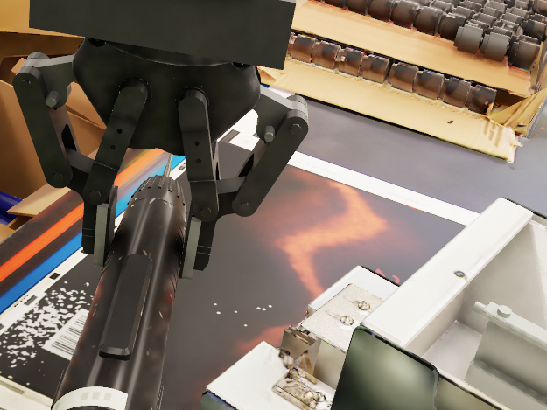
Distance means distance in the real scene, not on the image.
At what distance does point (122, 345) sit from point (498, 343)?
5.79 inches

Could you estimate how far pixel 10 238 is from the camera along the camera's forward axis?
0.536 m

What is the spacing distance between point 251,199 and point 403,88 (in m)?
0.451

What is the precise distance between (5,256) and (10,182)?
109.1 cm

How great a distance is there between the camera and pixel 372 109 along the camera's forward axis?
78.8 cm

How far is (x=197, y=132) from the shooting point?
39.1 centimetres

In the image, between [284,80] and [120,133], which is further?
[284,80]

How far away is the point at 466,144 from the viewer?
0.759m

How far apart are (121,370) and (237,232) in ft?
0.820

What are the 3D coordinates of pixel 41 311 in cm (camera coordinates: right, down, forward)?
(-12.8, 5.9, 48.2)

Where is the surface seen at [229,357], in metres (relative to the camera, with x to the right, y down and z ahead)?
(-0.024, 0.084, 0.478)

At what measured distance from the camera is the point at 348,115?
77.6 centimetres

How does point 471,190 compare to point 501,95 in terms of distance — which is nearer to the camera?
point 471,190

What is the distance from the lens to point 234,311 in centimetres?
51.3

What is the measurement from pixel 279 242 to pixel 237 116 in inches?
7.93

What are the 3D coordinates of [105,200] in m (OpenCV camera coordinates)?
(-0.080, -0.002, 0.416)

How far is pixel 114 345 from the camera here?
1.141 ft

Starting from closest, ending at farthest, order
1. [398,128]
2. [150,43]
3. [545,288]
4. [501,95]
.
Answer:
[150,43] → [545,288] → [398,128] → [501,95]

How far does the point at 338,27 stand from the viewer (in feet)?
2.867

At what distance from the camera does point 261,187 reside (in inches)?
16.20

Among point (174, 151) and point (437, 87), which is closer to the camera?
point (174, 151)

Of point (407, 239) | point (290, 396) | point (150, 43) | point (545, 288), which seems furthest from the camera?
point (407, 239)

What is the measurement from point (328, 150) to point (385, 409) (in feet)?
1.426
